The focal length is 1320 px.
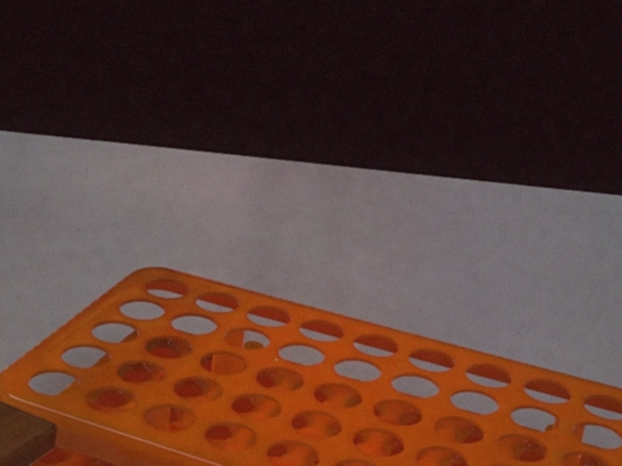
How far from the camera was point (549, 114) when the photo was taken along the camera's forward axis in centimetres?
174.2

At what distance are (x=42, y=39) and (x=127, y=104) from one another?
0.466 ft

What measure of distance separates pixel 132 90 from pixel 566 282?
1.173m

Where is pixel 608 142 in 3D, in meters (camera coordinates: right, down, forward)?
(0.392, -0.119, 1.738)

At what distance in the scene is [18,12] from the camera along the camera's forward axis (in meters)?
1.743

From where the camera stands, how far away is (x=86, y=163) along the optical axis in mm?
776

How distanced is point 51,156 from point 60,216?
9.0 centimetres

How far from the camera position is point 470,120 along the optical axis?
1766mm

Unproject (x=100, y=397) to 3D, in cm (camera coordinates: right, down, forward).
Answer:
(-8.1, 6.3, 50.5)

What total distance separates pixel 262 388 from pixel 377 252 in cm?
24.8

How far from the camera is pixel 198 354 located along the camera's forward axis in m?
0.480

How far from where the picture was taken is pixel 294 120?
5.884ft

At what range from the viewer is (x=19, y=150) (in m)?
0.783

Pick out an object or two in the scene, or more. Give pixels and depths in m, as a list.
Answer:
- orange plastic test tube rack (254, 420): 0.442 m

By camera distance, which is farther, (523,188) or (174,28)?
(174,28)

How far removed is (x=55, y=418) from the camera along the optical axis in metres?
0.433

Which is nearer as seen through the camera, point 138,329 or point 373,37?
point 138,329

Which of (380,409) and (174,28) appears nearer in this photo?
(380,409)
